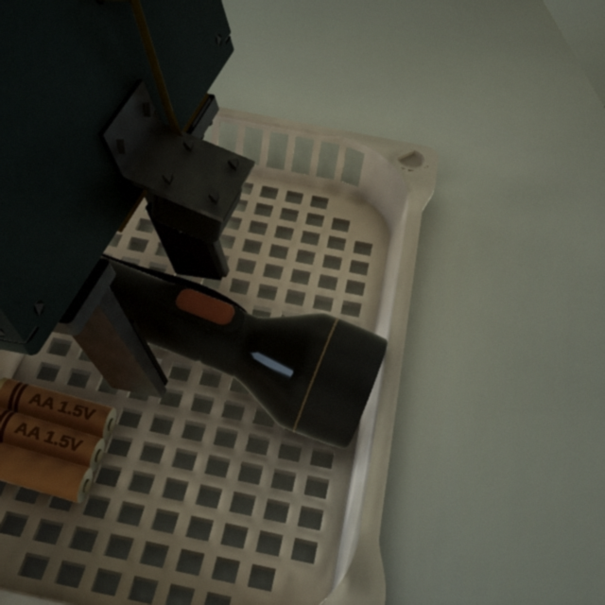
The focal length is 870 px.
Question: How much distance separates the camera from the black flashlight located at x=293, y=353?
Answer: 33.9 cm.

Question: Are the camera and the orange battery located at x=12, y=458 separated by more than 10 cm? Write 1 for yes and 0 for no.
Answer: 1

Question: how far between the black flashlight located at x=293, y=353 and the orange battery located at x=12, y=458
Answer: 11.6 cm.

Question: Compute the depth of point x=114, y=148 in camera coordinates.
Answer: 26.7 cm.

